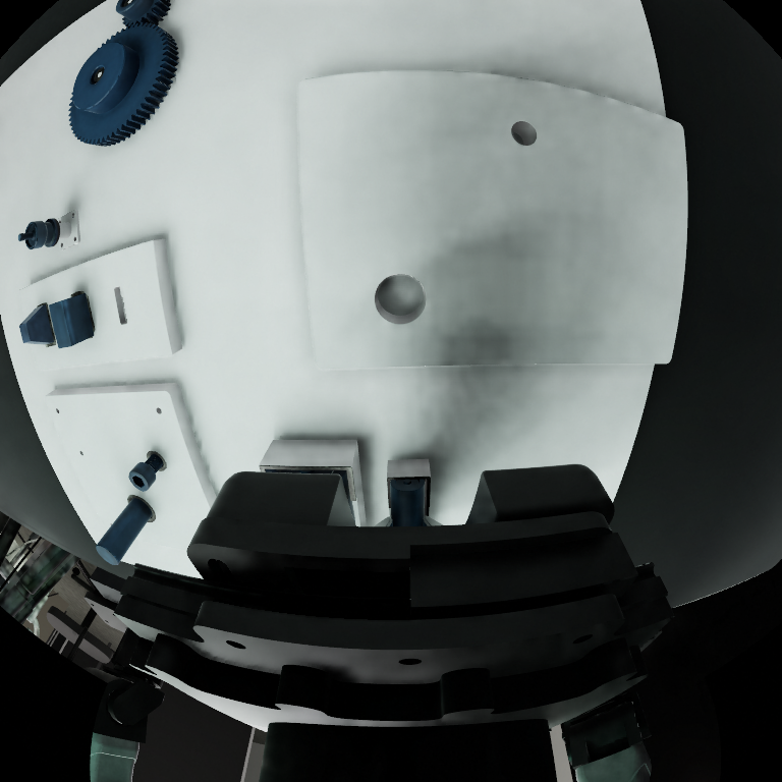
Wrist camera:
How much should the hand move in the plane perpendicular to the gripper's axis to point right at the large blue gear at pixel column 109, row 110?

It needs 128mm left and 196mm up.

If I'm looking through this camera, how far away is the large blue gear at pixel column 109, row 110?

I'd say 81mm.

